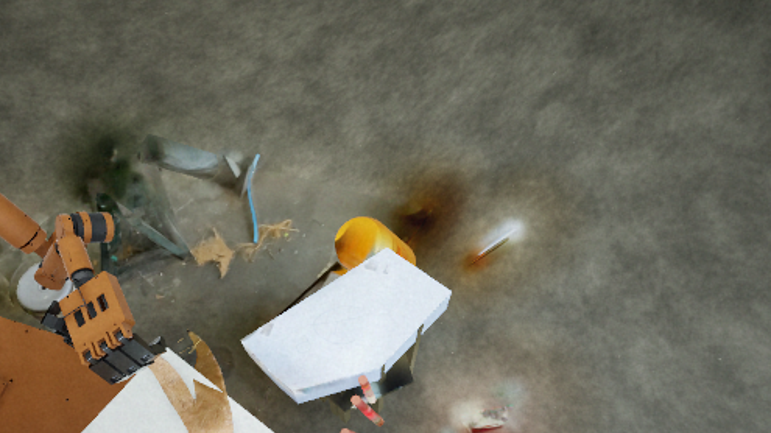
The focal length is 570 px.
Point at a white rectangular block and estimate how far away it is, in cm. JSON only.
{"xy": [363, 312], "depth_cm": 164.0}
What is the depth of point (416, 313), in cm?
162.5
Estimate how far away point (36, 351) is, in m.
1.964
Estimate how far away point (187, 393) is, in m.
1.463
